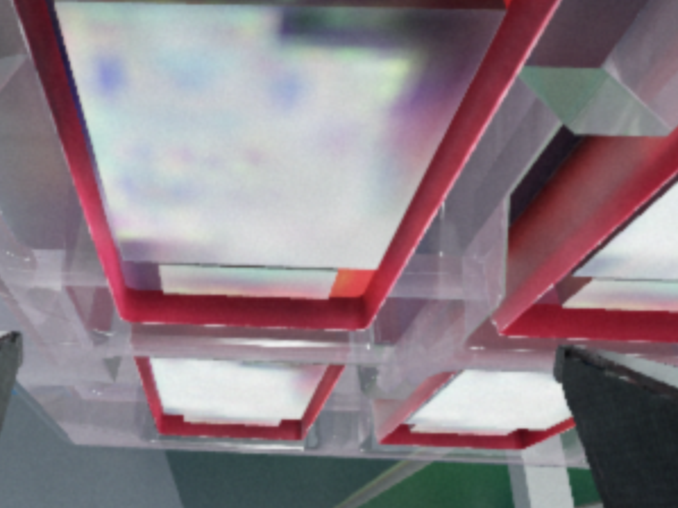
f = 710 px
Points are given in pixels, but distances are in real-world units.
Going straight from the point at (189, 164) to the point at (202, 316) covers 6.7 centimeters.
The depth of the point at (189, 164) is 10.2 centimeters.
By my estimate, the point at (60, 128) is 8.9 centimeters from the camera.
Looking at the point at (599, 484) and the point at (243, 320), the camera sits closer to the point at (599, 484).
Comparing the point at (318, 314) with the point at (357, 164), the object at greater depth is the point at (318, 314).
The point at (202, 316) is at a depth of 16.3 centimeters.
